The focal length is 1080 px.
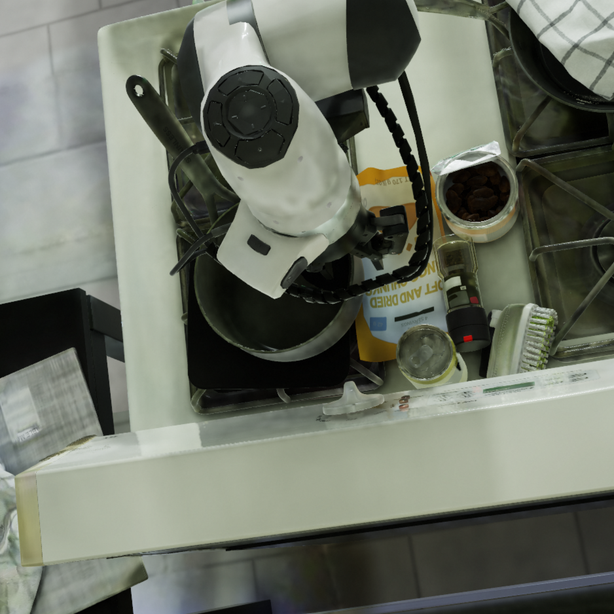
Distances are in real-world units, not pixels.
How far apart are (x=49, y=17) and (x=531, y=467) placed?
1.910 m

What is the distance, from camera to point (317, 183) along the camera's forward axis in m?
0.787

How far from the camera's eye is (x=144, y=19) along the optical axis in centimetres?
130.4

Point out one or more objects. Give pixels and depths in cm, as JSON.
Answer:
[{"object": "frying pan", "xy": [528, 55], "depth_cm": 113.2}, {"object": "open can", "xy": [474, 229], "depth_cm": 110.5}, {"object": "stove grate", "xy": [572, 190], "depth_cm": 111.8}]

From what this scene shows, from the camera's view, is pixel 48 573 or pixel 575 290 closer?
pixel 575 290

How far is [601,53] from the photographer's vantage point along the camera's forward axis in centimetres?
105.6

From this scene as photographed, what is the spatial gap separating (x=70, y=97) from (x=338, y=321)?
1499mm

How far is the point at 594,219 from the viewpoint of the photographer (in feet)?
3.818

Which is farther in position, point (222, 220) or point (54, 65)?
point (54, 65)

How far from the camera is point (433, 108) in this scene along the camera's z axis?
1.212 meters

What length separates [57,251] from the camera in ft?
7.547

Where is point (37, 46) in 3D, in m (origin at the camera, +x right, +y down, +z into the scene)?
(-0.601, -0.580, 2.411)

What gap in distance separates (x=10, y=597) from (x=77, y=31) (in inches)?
56.43

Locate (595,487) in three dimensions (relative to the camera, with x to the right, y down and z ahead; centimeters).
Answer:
(22.2, 13.9, 83.0)

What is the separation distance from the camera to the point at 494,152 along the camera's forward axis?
3.662ft

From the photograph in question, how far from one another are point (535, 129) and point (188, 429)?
51.2 centimetres

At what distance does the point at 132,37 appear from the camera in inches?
51.67

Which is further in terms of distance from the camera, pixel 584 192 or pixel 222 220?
pixel 584 192
